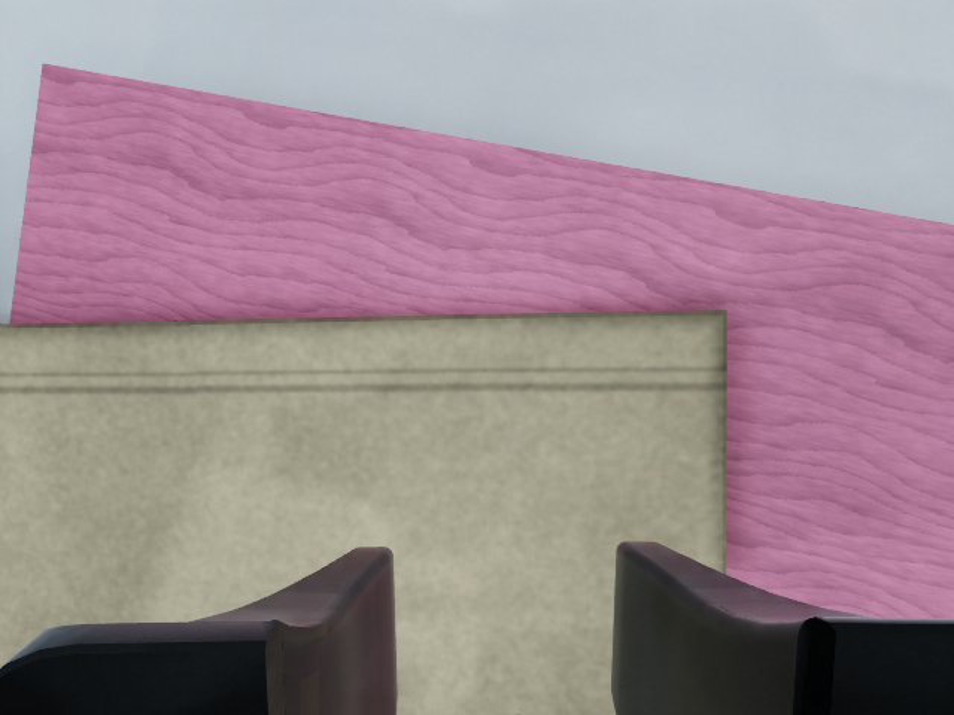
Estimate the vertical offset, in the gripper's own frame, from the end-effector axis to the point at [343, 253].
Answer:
Up 5.5 centimeters.
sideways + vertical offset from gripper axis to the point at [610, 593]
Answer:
Right 3.1 centimeters, then down 3.3 centimeters.
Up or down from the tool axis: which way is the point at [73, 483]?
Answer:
Down.
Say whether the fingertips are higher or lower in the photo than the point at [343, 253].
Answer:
Lower.
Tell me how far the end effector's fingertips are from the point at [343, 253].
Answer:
12.9 centimeters.
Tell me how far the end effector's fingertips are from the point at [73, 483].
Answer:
16.8 centimeters.
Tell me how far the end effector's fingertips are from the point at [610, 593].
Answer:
10.1 centimeters.
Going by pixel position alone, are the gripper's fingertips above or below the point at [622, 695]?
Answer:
Above.
